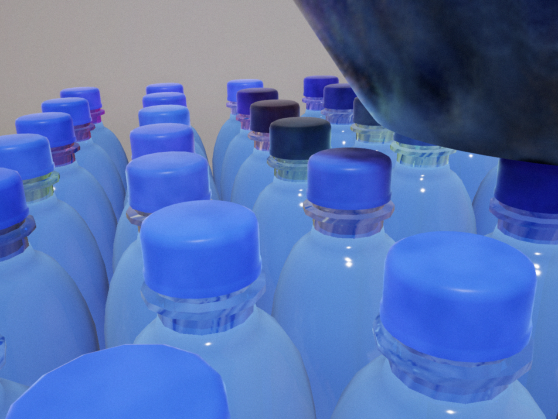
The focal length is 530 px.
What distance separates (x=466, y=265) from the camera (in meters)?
0.098

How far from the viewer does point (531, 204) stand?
0.159m

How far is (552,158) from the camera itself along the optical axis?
152 millimetres

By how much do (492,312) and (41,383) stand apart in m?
0.071

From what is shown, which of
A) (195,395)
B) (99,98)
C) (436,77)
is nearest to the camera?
(195,395)

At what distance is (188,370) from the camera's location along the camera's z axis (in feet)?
0.231

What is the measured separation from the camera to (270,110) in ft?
0.931

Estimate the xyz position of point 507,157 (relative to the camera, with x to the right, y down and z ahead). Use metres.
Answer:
(0.069, -0.016, 0.161)

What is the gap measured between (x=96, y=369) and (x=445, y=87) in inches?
4.88

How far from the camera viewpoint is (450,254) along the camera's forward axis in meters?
0.102

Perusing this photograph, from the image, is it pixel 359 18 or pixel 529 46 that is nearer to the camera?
pixel 529 46

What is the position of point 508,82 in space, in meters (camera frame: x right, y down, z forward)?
(0.060, -0.033, 0.139)

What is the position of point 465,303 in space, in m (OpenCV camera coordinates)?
(0.032, 0.016, 0.090)

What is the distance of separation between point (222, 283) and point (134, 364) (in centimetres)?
4.7

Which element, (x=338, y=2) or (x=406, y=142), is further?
(x=406, y=142)

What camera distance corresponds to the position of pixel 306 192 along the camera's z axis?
0.592 feet

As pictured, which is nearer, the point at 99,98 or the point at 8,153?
the point at 8,153

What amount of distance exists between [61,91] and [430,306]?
0.355m

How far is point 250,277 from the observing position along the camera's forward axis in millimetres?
123

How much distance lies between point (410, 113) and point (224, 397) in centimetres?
13.3

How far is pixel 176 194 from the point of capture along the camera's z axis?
17.0 cm

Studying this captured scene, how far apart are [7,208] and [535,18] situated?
154 millimetres

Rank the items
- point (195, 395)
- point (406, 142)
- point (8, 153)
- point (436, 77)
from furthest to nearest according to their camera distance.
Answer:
point (406, 142) > point (8, 153) > point (436, 77) > point (195, 395)
